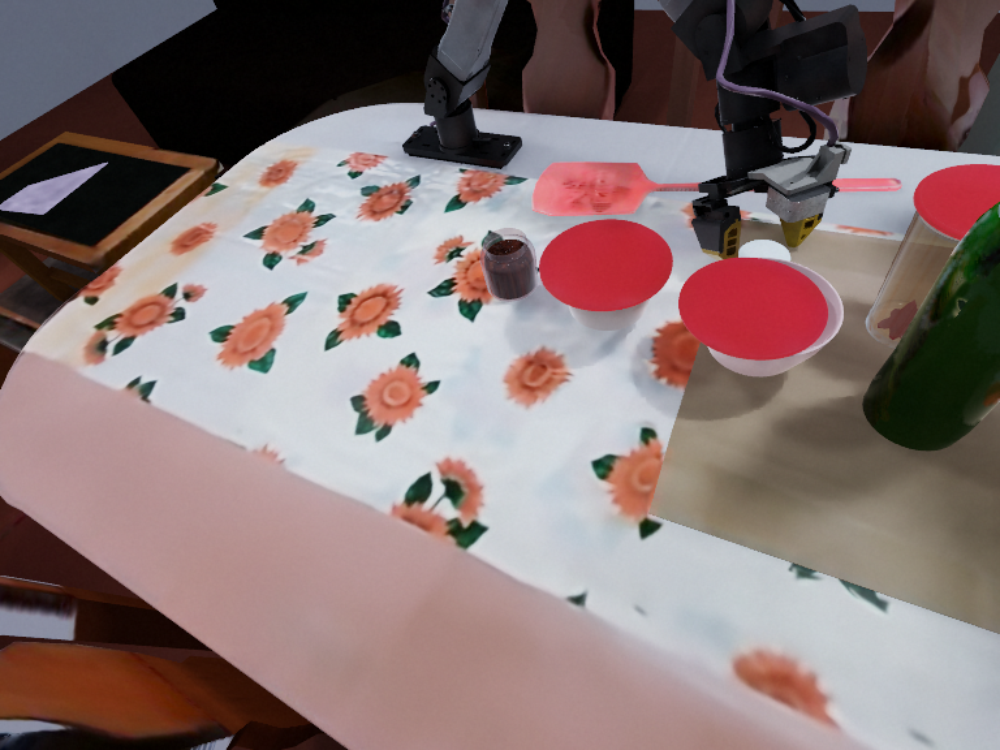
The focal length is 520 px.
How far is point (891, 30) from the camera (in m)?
0.631
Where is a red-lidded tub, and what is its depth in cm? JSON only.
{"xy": [749, 317], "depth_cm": 47.2}
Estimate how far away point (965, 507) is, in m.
0.422
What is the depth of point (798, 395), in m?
0.505
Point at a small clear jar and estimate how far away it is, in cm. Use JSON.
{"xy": [514, 275], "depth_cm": 60.6}
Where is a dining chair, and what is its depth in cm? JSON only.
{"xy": [561, 55], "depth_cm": 83.2}
